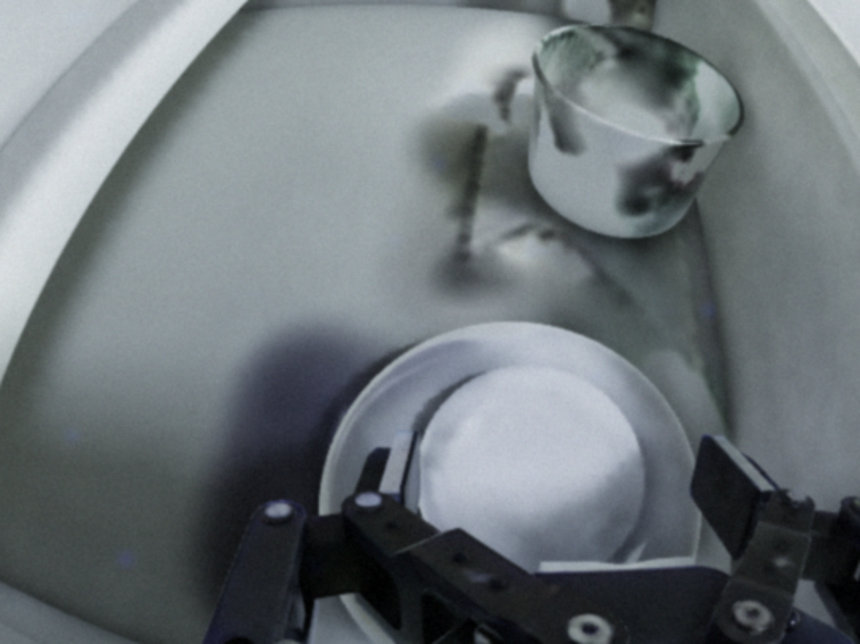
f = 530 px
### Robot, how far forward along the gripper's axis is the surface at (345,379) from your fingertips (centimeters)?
6.2 cm in the pointing direction.

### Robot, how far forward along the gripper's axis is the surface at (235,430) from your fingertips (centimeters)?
4.3 cm in the pointing direction.

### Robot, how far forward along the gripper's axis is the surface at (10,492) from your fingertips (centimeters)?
1.0 cm in the pointing direction.

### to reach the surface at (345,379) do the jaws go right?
No

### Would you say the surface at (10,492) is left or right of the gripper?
I'd say left.

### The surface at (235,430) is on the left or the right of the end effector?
It's left for the surface at (235,430).

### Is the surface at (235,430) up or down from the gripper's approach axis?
Shift down.

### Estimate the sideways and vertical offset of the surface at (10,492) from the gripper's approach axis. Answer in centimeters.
It's 26.1 cm to the left and 4.3 cm down in the gripper's frame.

